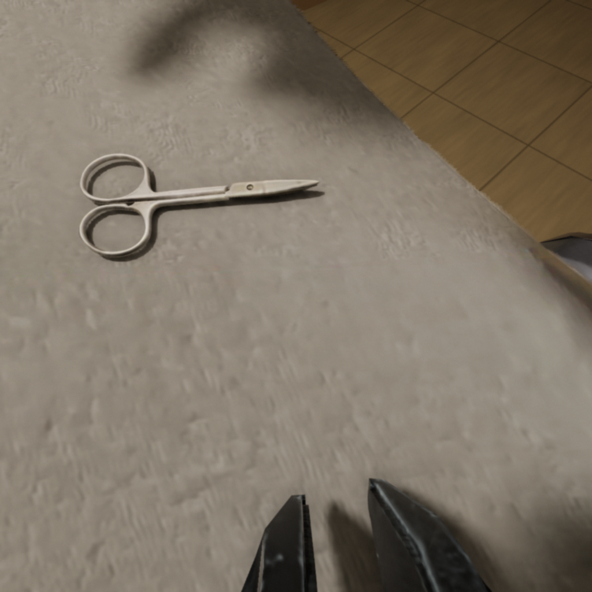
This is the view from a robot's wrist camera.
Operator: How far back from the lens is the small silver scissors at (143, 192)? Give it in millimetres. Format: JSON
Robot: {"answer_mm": 104}
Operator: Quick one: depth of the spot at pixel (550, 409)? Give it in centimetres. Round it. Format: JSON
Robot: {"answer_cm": 9}
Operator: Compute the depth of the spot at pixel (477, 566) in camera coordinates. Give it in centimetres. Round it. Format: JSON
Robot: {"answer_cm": 8}
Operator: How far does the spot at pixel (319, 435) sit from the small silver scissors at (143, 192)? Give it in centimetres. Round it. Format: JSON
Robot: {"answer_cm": 10}
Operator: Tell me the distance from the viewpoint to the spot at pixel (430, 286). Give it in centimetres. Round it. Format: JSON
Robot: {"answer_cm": 10}
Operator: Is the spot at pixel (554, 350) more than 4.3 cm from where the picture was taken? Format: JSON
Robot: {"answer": true}
